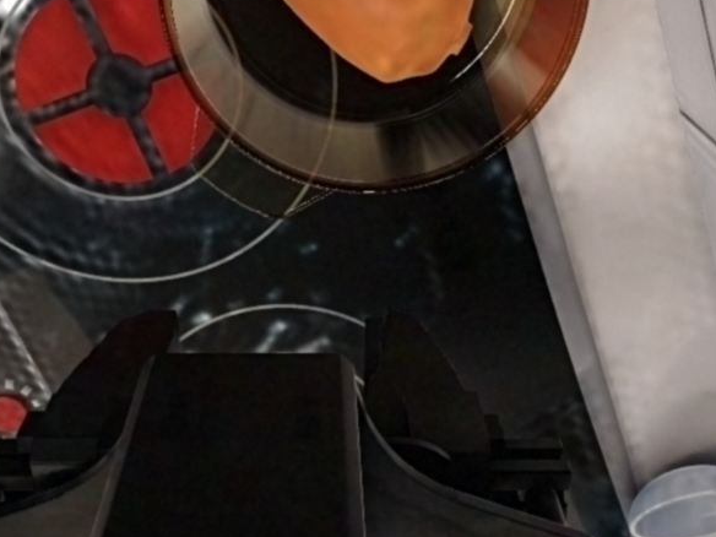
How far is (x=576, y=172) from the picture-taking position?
25.7 centimetres

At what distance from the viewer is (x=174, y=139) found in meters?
0.244

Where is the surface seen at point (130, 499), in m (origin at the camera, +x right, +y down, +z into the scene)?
(-0.024, 0.024, 0.104)

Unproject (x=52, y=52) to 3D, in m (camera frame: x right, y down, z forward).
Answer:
(-0.074, -0.052, 0.233)

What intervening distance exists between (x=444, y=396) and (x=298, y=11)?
93 mm

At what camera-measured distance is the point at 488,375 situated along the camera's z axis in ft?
0.915

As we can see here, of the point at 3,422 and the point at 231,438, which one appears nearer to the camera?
the point at 231,438

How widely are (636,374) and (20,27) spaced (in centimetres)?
19.1

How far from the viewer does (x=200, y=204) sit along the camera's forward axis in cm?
25.2

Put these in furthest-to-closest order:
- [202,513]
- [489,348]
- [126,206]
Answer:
[489,348], [126,206], [202,513]

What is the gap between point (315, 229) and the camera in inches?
10.11

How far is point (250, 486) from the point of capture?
0.348ft

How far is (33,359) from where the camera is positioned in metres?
0.271

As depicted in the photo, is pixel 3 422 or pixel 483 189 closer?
pixel 483 189

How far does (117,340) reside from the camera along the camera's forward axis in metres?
0.182

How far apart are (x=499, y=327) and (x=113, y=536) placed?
0.185m

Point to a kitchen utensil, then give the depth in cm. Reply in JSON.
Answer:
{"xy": [678, 519], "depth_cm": 30.5}

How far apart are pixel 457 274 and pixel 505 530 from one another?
0.128 metres
